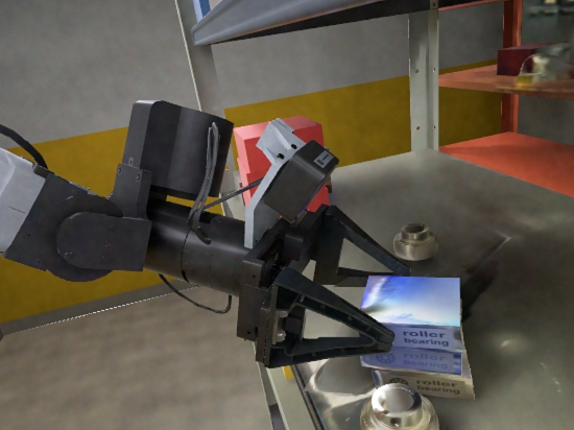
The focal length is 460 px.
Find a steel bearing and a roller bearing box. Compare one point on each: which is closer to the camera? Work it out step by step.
Steel bearing: pixel (403, 415), depth ≈ 26.3 cm
Roller bearing box: pixel (395, 299), depth ≈ 32.1 cm
Compare the depths: 26.3 < 32.1
Closer: steel bearing
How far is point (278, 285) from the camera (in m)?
0.266
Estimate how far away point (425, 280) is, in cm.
34.1
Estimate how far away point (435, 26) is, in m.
0.795
